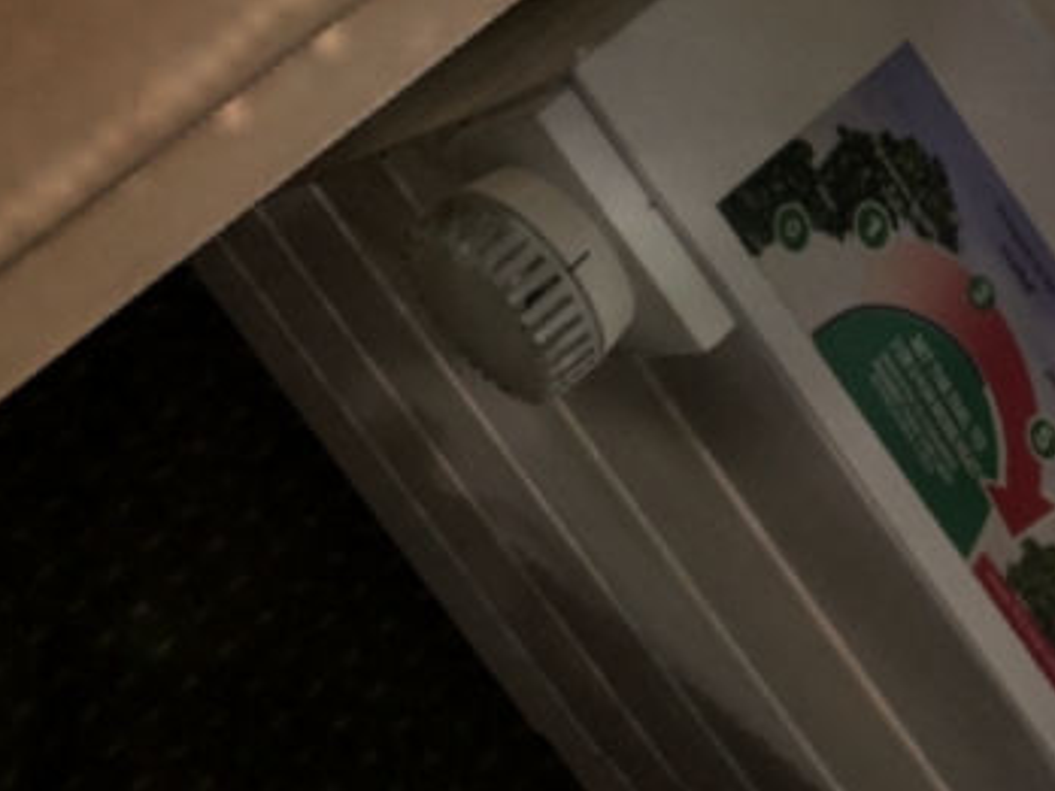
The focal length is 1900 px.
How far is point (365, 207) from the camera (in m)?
0.656
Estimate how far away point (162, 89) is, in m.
0.357
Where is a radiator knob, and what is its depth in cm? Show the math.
Pixel: (522, 283)
Endpoints: (421, 219), (580, 378)
Span in the image = √((580 - 421)² + (378 - 219)²) = 225 px
Real span ≈ 5.8 cm
Distance = focal length × real span / span in the image = 1900 × 5.8 / 225 = 49.0 cm
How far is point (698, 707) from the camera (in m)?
0.707
